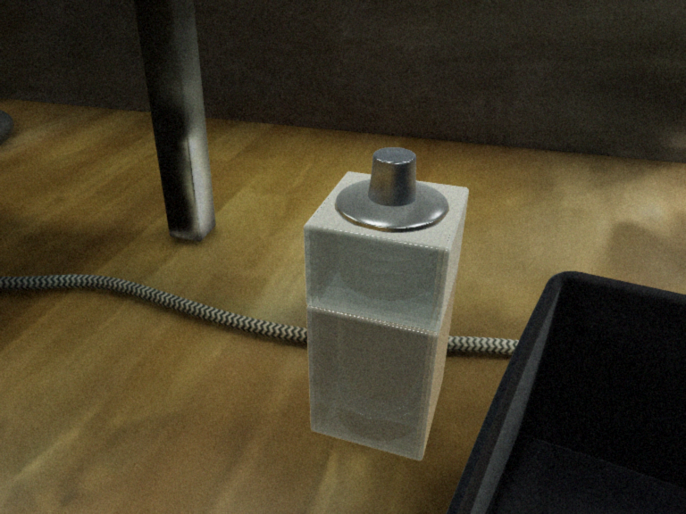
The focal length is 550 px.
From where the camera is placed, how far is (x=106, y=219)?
0.300m

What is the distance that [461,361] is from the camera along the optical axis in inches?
8.15

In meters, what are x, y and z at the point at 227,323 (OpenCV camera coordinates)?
(-0.046, 0.027, 0.219)

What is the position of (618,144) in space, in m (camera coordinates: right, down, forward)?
(0.190, -0.078, 0.378)

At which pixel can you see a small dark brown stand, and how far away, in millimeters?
[187,175], 259 millimeters

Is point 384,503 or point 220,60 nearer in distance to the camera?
point 384,503

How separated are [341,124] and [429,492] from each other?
1.032 ft

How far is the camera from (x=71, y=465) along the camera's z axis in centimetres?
16.7

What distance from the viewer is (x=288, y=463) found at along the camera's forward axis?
0.168 m

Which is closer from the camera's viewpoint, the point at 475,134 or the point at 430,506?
the point at 430,506

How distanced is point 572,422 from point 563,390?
0.49 inches

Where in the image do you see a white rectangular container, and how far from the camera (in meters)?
(389, 398), 0.159 meters

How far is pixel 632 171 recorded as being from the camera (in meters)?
0.361

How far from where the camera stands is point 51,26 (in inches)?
17.43

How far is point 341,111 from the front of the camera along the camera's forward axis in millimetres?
417

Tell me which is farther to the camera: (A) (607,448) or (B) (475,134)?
(B) (475,134)

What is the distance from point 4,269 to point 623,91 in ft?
1.236

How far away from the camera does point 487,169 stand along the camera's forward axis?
14.31 inches

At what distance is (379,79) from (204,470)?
1.015ft
